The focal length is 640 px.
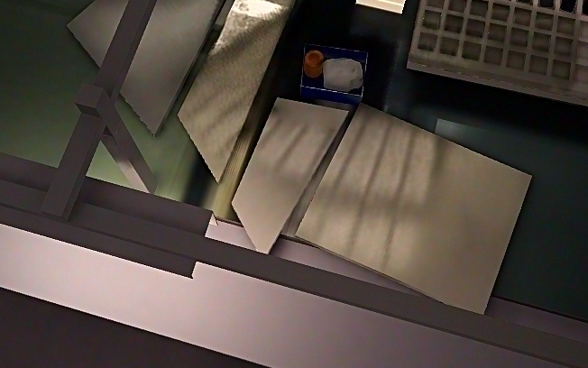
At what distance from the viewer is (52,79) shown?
1.656 metres

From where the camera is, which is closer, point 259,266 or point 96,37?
point 259,266

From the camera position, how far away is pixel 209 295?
4.920 feet

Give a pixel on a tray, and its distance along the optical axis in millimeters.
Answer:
(491, 52), 1634 millimeters

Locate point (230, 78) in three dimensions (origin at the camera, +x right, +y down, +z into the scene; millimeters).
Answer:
(-164, -270, 1648)

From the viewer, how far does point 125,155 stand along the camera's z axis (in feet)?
4.232

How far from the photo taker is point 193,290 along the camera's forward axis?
150.2 centimetres

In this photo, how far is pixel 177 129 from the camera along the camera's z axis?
1.616 m

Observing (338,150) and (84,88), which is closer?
(84,88)

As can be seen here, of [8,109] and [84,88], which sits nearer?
[84,88]

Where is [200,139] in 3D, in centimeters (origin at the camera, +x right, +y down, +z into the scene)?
(-23.2, -11.1, 159.2)

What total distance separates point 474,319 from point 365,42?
0.893m

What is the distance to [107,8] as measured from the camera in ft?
5.588

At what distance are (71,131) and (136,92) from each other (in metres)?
0.190

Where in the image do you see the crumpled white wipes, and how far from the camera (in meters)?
[348,71], 1.604 meters

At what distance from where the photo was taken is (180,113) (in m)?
1.614

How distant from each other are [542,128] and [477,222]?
0.320 metres

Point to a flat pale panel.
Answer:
(262,203)

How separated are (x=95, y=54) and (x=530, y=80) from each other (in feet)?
3.630

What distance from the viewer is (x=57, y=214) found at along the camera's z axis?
1.061 m

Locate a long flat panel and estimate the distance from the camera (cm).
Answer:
[230, 88], 163.8 cm
